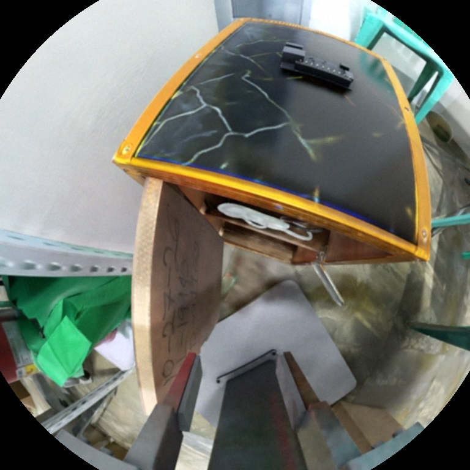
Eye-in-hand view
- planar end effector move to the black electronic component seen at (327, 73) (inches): 3 to the right, then 8 up
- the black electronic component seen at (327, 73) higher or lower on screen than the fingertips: higher
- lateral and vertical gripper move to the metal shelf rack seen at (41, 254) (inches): 8 to the left, then 2 up
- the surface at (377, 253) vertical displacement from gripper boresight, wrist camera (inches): 2 up
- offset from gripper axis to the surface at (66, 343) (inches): 9 to the left, then 3 down
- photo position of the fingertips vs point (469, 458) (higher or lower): higher
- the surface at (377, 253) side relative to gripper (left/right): right
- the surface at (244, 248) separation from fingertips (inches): 16
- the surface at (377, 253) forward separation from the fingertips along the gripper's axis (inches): 2
